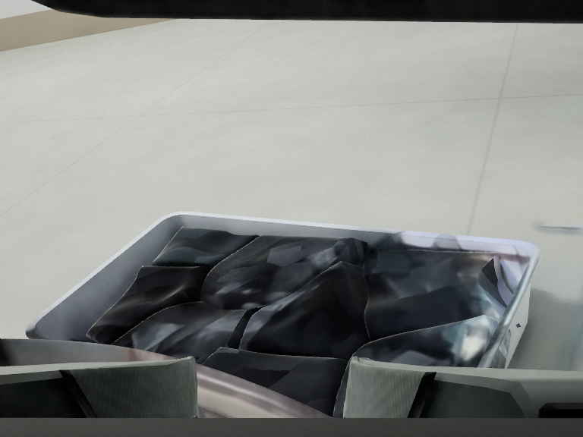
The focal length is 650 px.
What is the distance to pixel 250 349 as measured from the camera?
0.453m

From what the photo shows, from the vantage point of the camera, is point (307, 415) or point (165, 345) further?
point (165, 345)

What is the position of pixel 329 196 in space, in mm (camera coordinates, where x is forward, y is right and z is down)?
(738, 43, -25)

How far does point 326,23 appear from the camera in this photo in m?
1.495

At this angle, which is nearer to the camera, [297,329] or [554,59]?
[297,329]

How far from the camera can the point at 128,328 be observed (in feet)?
1.647

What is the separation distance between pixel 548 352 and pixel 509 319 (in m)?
0.077

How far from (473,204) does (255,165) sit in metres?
0.305

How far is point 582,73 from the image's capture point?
0.932 meters

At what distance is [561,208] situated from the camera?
0.628m

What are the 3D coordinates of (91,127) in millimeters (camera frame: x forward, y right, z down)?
(1127, -346, -158)

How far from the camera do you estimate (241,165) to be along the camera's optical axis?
0.862m

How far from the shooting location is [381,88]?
1.031 meters

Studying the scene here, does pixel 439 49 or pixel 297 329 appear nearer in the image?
pixel 297 329

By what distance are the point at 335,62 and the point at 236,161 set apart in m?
0.422

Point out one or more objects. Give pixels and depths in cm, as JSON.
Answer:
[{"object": "black glossy scrap", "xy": [275, 278], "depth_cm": 51.9}]

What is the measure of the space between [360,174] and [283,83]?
0.427m

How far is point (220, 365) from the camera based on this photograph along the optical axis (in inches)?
17.03
